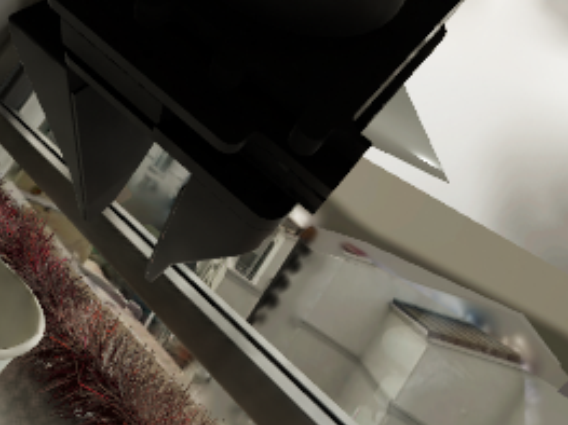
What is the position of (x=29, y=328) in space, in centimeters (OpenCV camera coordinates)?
(-9.5, 4.2, 18.4)

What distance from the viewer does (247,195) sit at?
0.317 ft

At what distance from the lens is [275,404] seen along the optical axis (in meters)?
0.53

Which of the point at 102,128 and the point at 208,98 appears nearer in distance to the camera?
the point at 208,98

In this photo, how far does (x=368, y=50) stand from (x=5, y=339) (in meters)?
0.17

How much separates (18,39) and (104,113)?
0.091 ft

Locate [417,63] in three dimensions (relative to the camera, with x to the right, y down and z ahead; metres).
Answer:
(0.038, -0.043, 0.140)

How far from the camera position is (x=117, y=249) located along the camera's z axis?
0.68 m

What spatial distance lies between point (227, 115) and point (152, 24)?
0.96 inches

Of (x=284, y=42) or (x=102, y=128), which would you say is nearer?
(x=284, y=42)

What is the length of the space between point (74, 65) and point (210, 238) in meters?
0.05

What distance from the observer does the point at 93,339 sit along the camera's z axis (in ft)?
1.21

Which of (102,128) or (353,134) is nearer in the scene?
(353,134)

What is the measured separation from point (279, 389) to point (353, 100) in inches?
18.78

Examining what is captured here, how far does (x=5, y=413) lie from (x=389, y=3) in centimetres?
33.7

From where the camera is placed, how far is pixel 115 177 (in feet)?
0.53

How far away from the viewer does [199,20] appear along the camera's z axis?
0.09 meters

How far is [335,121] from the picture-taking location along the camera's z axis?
8.9 cm

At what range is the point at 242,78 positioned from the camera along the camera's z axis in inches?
3.64

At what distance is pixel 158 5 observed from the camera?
0.09 metres

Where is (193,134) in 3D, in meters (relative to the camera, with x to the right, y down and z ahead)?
(-0.019, -0.017, 0.101)
